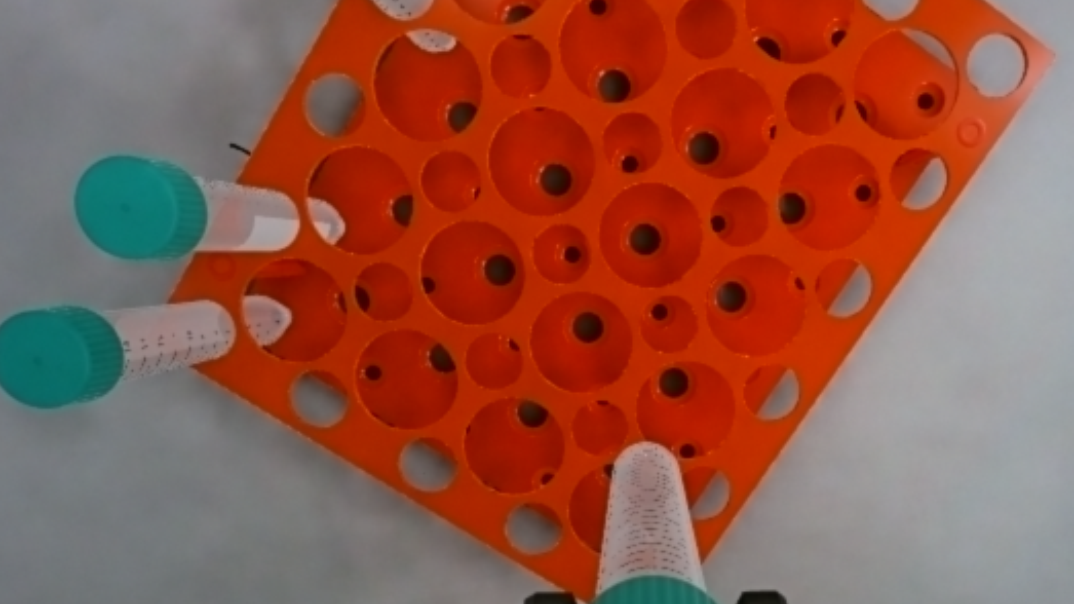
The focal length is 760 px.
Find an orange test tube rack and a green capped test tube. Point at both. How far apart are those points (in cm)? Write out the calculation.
Orange test tube rack: pixel (699, 48), depth ≈ 25.2 cm
Green capped test tube: pixel (165, 335), depth ≈ 18.3 cm
Difference in the image plane ≈ 16.6 cm
Depth difference = 25.2 - 18.3 = 6.9 cm
Distance = √(difference in the image plane² + depth difference²) = √(16.6² + 6.9²) = 18.0 cm
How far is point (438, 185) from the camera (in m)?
0.26
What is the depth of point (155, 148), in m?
0.26
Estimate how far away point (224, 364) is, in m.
0.22
